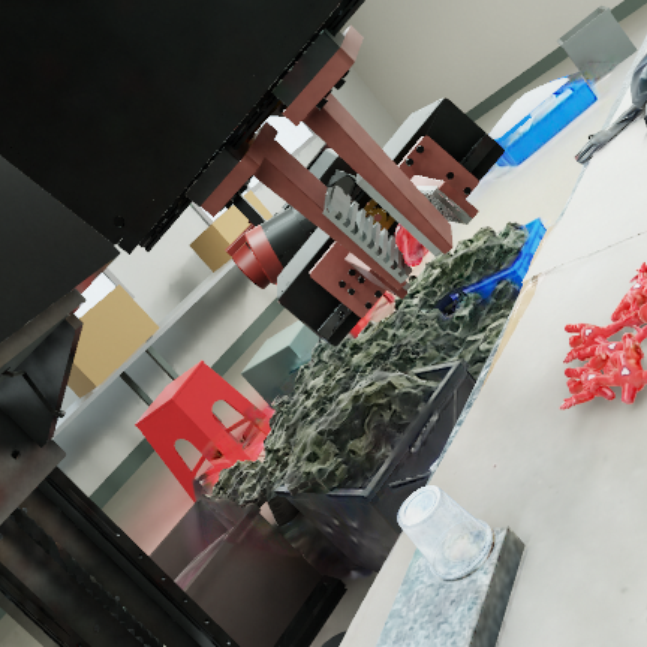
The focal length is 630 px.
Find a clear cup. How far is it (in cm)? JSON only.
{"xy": [436, 517], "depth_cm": 31.0}
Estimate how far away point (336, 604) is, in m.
1.693
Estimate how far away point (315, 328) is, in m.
0.355
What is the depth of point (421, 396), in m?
1.513
